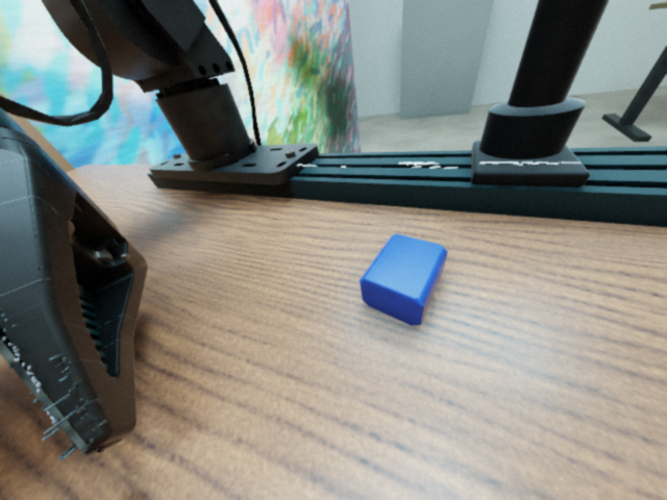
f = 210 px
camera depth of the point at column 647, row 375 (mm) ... 63
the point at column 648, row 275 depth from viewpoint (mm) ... 85
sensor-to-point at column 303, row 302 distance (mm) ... 104
